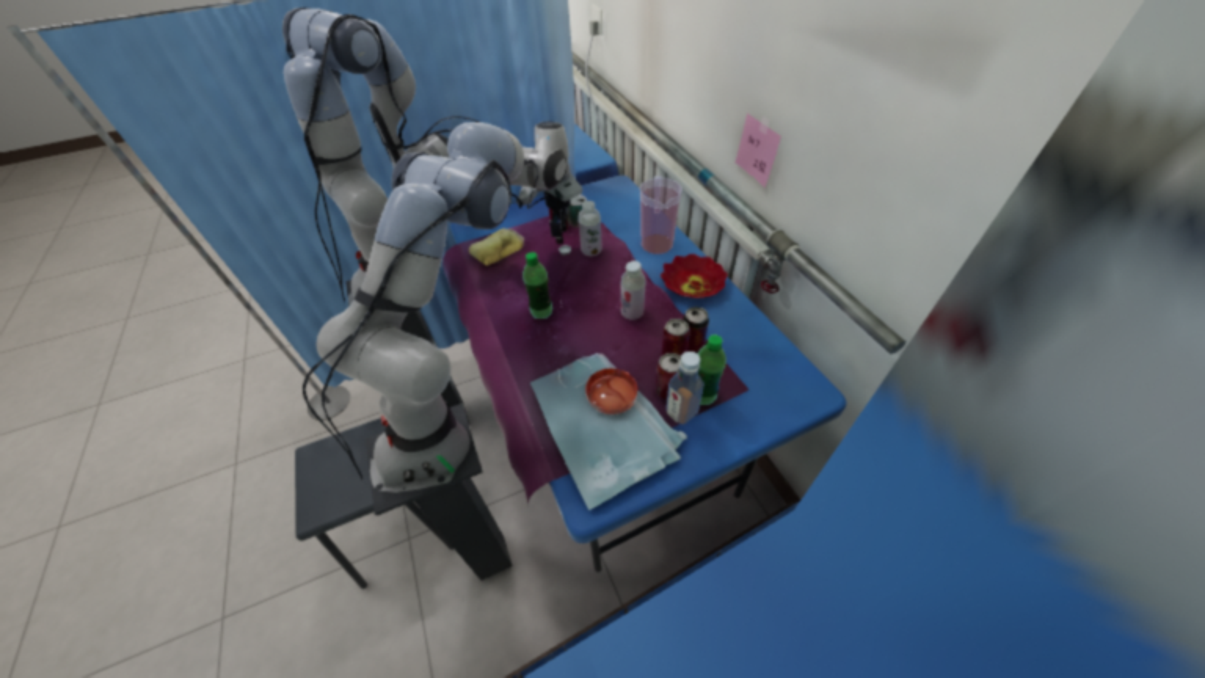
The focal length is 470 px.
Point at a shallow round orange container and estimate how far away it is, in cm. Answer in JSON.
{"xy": [603, 390], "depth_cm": 113.2}
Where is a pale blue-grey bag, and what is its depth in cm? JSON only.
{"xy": [639, 430], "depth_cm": 107.1}
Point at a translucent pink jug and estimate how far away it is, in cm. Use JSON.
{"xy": [655, 190], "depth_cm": 146.5}
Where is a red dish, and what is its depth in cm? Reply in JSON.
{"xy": [706, 278], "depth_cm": 142.9}
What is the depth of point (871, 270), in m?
1.038
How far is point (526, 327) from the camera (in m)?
1.323
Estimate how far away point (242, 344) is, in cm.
234.4
